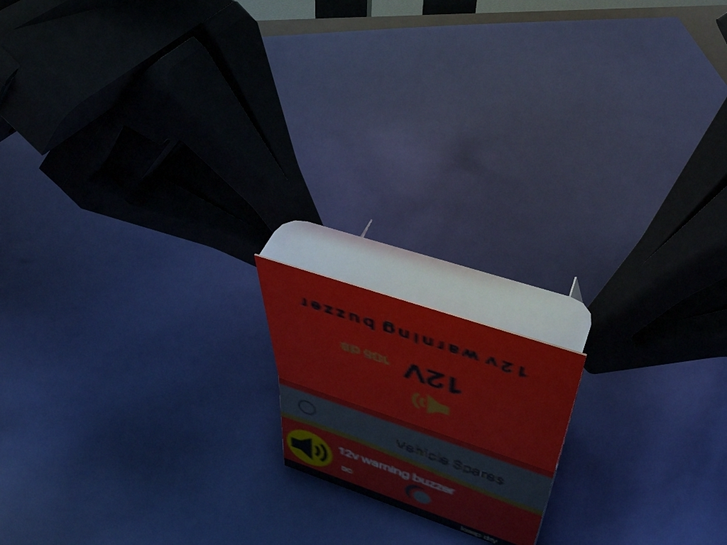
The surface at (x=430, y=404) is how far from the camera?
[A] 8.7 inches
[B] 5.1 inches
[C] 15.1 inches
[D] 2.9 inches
A
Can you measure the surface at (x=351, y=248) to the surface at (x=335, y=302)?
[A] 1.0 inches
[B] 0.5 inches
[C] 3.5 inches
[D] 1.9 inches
B
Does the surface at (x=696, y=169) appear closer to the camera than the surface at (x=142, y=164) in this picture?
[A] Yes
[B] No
A
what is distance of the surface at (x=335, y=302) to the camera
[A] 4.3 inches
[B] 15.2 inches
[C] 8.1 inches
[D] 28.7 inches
C
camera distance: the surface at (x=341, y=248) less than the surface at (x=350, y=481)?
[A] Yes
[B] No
A
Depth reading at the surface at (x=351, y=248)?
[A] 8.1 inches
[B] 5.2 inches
A
